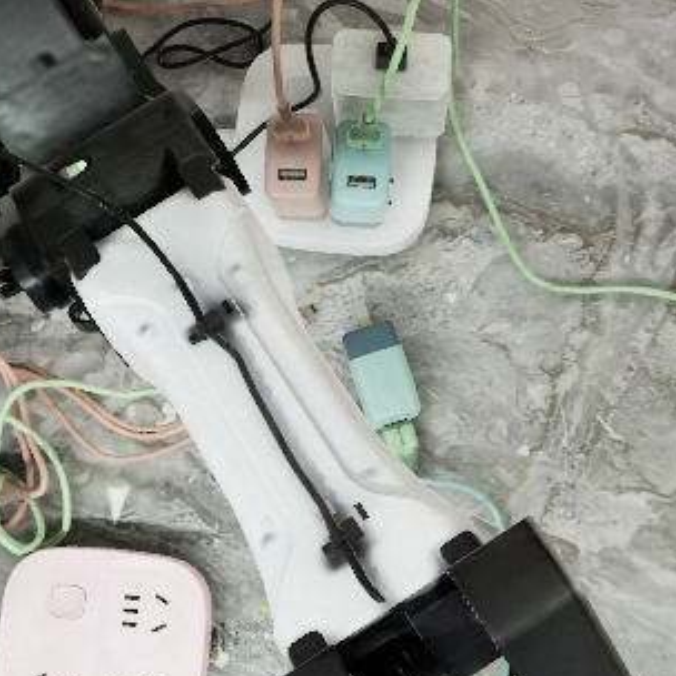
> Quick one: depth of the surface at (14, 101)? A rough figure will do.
55 cm
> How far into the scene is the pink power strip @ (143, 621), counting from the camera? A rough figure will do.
71 cm
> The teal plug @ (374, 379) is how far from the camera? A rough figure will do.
71 cm
